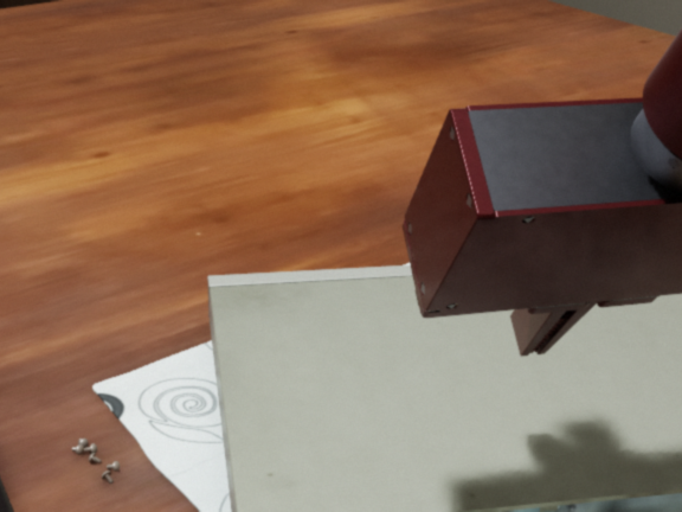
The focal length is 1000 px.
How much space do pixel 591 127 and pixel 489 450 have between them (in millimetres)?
260

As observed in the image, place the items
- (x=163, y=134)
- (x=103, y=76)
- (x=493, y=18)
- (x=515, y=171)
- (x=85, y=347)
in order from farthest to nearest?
1. (x=493, y=18)
2. (x=103, y=76)
3. (x=163, y=134)
4. (x=85, y=347)
5. (x=515, y=171)

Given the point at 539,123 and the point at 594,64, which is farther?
the point at 594,64

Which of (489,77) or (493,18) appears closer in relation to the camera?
(489,77)

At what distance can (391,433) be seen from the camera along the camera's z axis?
1.862ft

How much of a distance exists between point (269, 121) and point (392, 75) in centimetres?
23.5

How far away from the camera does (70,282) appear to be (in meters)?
0.791

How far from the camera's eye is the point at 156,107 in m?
1.148

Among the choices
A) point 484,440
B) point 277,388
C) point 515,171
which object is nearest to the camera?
point 515,171

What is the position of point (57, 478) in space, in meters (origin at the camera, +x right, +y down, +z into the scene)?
(-0.167, 0.131, 0.591)

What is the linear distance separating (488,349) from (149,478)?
0.746 feet

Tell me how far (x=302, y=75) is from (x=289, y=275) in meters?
0.599

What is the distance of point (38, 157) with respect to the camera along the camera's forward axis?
1.008 m

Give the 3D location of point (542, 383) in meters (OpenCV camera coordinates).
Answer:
(0.125, 0.079, 0.616)

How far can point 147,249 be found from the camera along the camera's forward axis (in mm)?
845

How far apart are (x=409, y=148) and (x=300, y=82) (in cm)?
24.1

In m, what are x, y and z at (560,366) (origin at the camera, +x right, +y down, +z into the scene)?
(0.140, 0.070, 0.633)

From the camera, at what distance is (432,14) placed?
61.48 inches

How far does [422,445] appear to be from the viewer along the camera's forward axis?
0.559 meters

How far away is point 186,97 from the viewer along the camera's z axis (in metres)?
1.180

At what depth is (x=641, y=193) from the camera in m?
0.337

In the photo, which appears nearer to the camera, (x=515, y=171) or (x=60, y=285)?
(x=515, y=171)

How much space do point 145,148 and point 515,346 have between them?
1.733 ft
